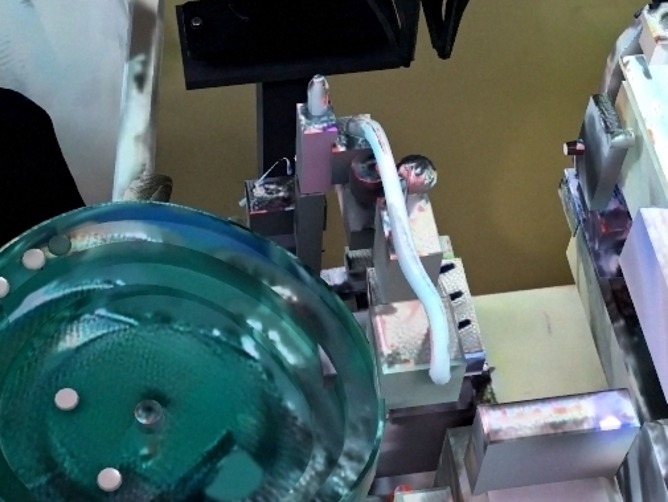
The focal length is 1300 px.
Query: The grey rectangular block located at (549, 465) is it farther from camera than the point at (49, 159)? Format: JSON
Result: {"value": false}
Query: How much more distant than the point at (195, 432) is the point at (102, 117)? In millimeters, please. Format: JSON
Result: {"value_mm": 866}
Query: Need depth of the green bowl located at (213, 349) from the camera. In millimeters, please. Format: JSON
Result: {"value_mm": 887}
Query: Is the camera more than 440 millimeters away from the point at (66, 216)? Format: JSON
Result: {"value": true}
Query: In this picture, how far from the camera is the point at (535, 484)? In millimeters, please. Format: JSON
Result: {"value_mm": 868}
